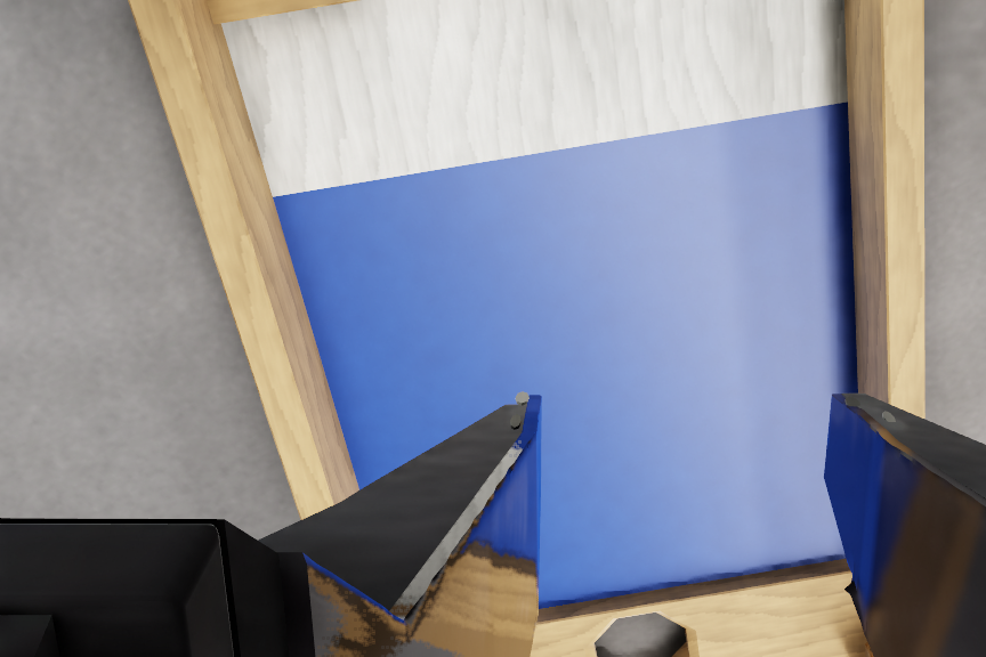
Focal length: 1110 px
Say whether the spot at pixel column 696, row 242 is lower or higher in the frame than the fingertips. higher
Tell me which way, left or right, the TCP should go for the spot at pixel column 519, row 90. left
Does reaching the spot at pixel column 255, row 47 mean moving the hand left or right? left
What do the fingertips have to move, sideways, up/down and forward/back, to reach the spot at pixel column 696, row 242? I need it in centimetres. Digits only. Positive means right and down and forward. [0.8, -0.3, 7.2]
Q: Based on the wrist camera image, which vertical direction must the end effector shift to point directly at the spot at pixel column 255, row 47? up
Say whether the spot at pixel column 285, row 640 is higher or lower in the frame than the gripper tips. lower
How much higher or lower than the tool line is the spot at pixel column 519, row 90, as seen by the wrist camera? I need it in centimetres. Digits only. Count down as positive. -2.9
